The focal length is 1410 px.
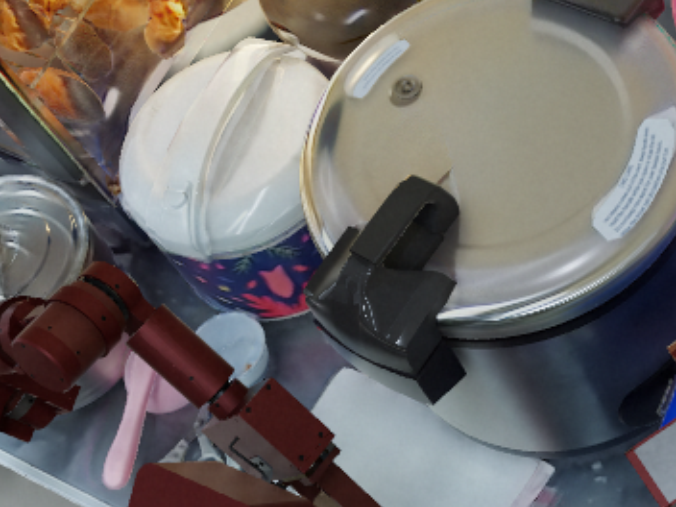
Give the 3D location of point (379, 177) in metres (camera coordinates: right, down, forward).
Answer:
(0.038, -0.069, 1.291)

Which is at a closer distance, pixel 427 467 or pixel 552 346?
pixel 552 346

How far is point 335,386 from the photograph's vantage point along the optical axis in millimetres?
1592

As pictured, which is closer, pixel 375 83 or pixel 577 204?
pixel 577 204

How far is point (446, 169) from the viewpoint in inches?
50.13

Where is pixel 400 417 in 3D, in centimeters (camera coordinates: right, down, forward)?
(6.9, 18.1, 154.7)

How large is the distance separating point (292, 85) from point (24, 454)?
0.533 metres

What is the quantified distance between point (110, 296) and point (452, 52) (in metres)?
0.399

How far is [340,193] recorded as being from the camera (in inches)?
51.04

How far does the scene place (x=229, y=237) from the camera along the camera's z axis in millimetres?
1504

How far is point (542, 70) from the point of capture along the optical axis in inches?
50.88

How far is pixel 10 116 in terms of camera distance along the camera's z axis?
60.08 inches

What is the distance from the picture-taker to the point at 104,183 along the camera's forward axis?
164.3 cm

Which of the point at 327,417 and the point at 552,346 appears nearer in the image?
the point at 552,346

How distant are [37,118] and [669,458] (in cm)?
89.0

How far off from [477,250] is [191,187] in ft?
1.288

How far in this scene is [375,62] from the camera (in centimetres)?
135.8
